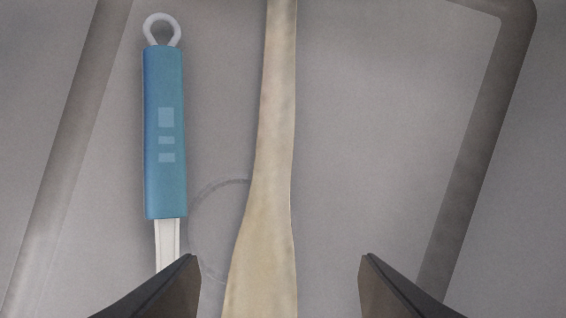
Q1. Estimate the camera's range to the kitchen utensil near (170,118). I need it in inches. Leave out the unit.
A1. 6.1

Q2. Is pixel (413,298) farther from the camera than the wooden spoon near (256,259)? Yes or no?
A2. no

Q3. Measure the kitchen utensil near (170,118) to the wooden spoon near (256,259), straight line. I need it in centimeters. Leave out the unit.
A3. 5.7

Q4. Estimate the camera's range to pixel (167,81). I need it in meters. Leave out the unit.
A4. 0.155

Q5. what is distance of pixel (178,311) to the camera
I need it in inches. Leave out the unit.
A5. 3.7

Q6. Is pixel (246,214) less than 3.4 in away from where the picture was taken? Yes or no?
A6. no

